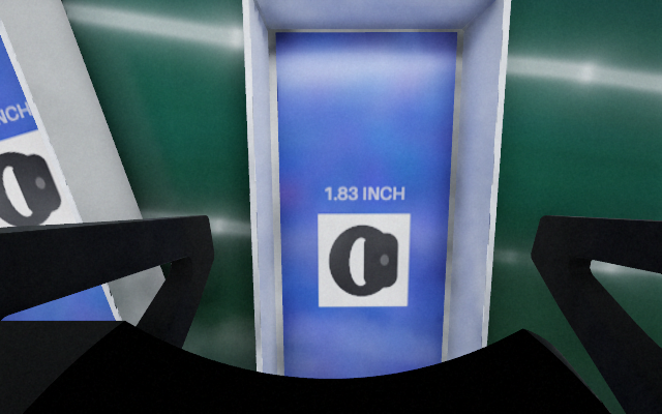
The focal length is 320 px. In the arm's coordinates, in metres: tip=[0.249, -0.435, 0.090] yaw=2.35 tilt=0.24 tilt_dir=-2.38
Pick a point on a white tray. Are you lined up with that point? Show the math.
White tray: at (465, 237)
Where the gripper would land: (366, 224)
Error right in the image ≈ 0.031 m
Error up in the image ≈ -0.003 m
Image right, in the arm's axes = (cos(yaw), sin(yaw)) = (cos(2.35), sin(2.35)) = (-0.703, 0.711)
Image up, in the arm's axes = (-sin(yaw), cos(yaw)) = (-0.711, -0.703)
Move = error right · image right + error up · image up = 0.031 · (-0.703, 0.711) + (-0.003) · (-0.711, -0.703) = (-0.020, 0.024) m
Target = tip + move = (0.249, -0.435) + (-0.020, 0.024) = (0.229, -0.411) m
Length of the move = √((-0.020)² + 0.024²) = 0.031 m
Lined up (within 0.02 m)? 0.031 ≥ 0.02, so no
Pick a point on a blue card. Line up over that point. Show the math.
Blue card: at (345, 135)
Where the gripper would land: (366, 224)
Error right in the image ≈ -0.008 m
Error up in the image ≈ 0.032 m
Image right, in the arm's axes = (cos(yaw), sin(yaw)) = (cos(2.35), sin(2.35)) = (-0.703, 0.711)
Image up, in the arm's axes = (-sin(yaw), cos(yaw)) = (-0.711, -0.703)
Move = error right · image right + error up · image up = -0.008 · (-0.703, 0.711) + 0.032 · (-0.711, -0.703) = (-0.017, -0.028) m
Target = tip + move = (0.249, -0.435) + (-0.017, -0.028) = (0.232, -0.463) m
Length of the move = √((-0.017)² + (-0.028)²) = 0.033 m
Lined up to begin with (within 0.02 m)? 0.033 ≥ 0.02, so no
